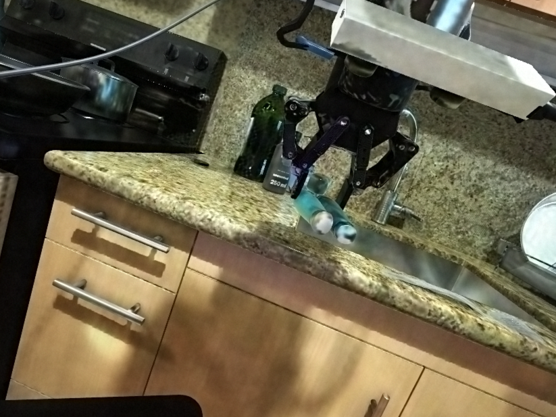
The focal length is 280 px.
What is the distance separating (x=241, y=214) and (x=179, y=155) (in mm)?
417

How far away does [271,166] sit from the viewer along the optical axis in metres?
0.744

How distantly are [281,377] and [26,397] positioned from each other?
49.6cm

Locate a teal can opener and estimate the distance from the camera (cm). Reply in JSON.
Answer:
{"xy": [324, 215], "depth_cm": 22.7}

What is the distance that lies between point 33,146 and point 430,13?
1.752 ft

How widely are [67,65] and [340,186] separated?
0.842 metres

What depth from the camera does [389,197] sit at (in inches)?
35.38

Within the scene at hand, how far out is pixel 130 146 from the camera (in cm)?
64.5

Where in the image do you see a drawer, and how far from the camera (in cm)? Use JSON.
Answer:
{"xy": [100, 352], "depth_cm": 52.6}

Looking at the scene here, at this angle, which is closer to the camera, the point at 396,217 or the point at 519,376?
the point at 519,376

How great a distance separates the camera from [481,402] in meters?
0.450

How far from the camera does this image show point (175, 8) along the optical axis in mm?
948

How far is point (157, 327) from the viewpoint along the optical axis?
502 millimetres

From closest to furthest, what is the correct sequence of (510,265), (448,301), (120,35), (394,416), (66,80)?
(448,301)
(394,416)
(66,80)
(510,265)
(120,35)

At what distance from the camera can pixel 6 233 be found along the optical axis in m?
0.448

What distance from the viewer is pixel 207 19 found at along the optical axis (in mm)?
941

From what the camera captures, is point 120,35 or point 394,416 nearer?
point 394,416

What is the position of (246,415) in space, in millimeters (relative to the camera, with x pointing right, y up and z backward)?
(-53, -352, -509)

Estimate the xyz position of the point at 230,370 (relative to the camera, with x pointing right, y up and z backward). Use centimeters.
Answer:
(-8.0, -27.0, -49.7)
